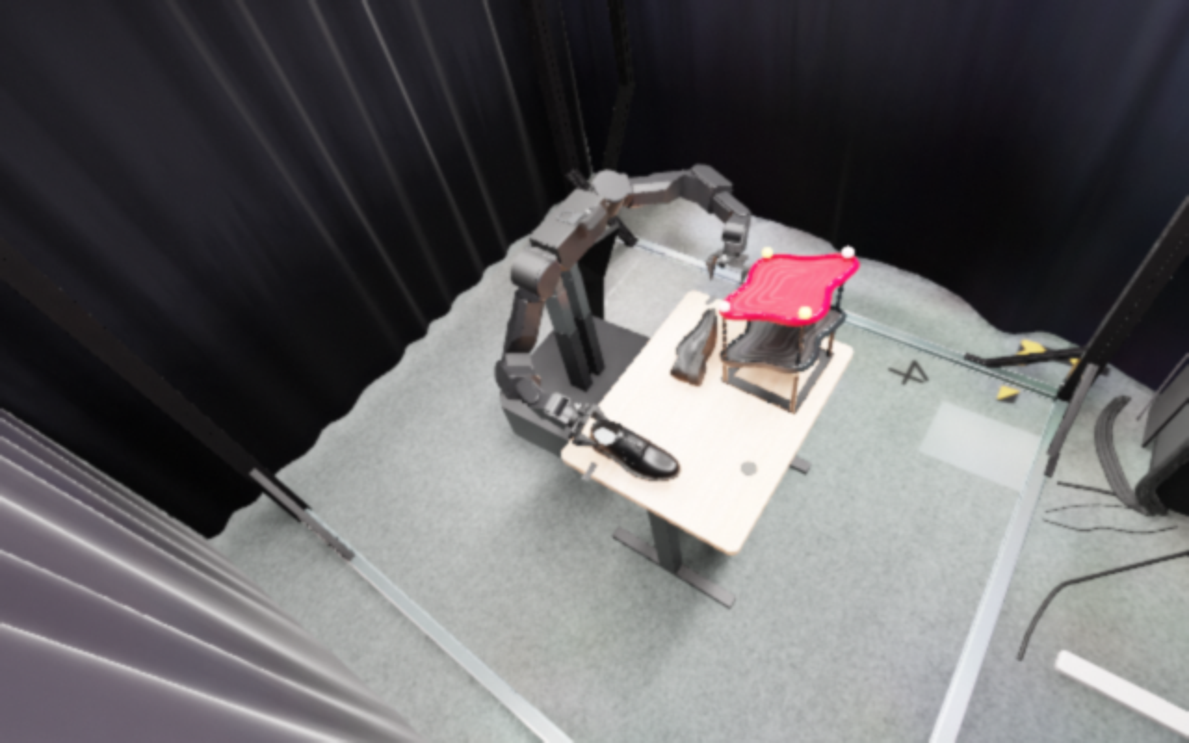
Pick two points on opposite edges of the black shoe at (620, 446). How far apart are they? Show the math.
Real span ≈ 28.8 cm
Opposite edges: (590, 428), (676, 479)
Span in the image = sqrt((676 - 590)^2 + (479 - 428)^2) = 100 px
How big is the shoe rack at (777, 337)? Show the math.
Real span ≈ 44.6 cm
Opposite edges: (754, 396), (800, 256)
Span in the image = sqrt((800 - 754)^2 + (396 - 256)^2) = 147 px
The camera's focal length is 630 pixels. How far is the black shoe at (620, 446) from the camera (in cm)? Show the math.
Depth = focal length * real span / span in the image = 630 * 28.8 / 100 = 181.4 cm
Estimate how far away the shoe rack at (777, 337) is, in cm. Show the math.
Depth = focal length * real span / span in the image = 630 * 44.6 / 147 = 191.1 cm
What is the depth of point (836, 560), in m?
2.28
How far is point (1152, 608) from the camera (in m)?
2.02
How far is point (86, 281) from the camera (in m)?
2.02
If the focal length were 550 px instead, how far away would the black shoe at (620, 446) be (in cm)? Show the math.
Depth = focal length * real span / span in the image = 550 * 28.8 / 100 = 158.4 cm
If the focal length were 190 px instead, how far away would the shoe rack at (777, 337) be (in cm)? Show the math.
Depth = focal length * real span / span in the image = 190 * 44.6 / 147 = 57.6 cm
